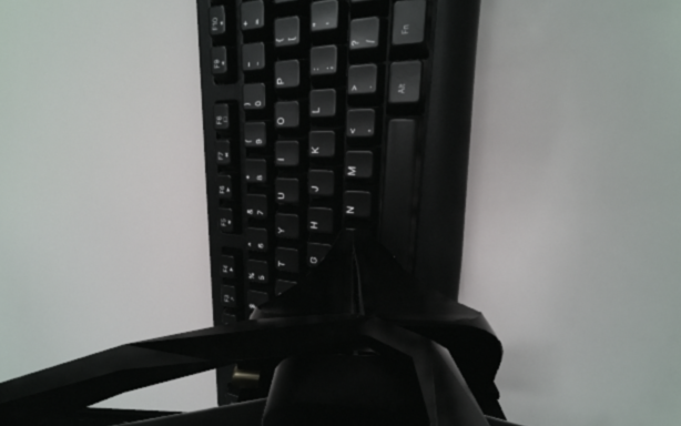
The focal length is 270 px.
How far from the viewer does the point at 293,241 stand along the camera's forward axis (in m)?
0.152

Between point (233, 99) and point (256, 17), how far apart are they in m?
0.041

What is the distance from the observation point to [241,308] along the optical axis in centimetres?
16.8

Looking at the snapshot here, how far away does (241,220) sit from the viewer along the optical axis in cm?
15.8

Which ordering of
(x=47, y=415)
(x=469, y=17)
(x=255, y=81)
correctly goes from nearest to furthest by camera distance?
(x=47, y=415), (x=469, y=17), (x=255, y=81)

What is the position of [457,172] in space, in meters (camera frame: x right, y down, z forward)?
(0.054, -0.019, 0.125)

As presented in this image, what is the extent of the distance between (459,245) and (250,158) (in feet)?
0.386

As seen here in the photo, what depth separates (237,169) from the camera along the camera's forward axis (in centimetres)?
15.7

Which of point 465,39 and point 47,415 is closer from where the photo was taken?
point 47,415

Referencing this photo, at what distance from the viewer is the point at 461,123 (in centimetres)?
12.1

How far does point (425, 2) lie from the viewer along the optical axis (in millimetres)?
110

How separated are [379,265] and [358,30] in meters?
0.103

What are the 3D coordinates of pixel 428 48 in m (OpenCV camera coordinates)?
(0.039, -0.072, 0.118)

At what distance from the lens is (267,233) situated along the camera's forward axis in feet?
0.485

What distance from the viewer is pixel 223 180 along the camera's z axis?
15.0 centimetres

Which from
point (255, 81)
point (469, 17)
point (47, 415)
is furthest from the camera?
point (255, 81)

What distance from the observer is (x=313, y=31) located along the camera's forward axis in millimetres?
124

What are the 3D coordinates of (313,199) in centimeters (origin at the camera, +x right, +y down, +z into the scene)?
(-1.5, -0.8, 14.7)

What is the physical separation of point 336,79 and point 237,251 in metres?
0.112

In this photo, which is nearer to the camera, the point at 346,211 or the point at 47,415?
the point at 47,415

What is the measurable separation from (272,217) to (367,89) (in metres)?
0.083

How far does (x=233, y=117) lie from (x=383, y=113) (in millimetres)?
81
